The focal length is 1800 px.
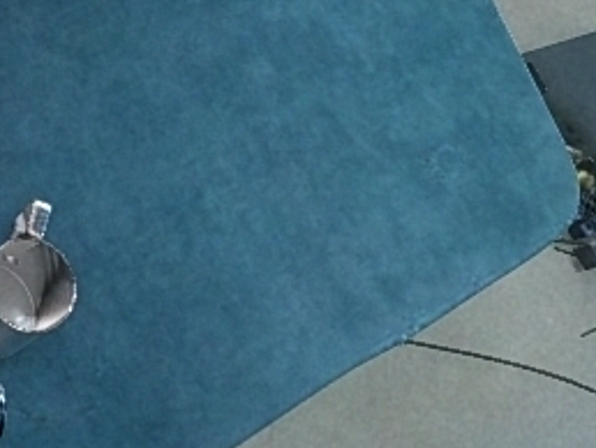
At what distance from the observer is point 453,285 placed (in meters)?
1.45

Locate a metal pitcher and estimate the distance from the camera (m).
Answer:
(42, 280), 1.235 m

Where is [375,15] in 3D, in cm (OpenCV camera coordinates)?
(6.3, -17.0, 147.8)

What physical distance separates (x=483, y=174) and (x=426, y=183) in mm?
60

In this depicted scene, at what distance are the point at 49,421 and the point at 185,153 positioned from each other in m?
0.24

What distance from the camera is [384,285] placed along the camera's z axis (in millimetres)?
1416

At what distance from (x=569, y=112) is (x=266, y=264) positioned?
47.81 inches

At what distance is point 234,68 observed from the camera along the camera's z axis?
1.40 meters

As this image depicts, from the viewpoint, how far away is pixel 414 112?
147.3 cm

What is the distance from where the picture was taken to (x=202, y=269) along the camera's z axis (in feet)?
4.39

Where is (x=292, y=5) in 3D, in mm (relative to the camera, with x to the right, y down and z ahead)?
(-5, -173, 1438)

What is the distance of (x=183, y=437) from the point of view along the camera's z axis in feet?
4.25

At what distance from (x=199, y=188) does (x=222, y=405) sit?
0.17 metres

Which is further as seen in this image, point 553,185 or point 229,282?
point 553,185

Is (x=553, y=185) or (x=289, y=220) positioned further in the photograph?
(x=553, y=185)

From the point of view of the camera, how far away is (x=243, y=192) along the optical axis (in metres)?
1.37

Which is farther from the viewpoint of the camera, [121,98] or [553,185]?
[553,185]

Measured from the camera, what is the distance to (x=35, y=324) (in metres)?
1.25
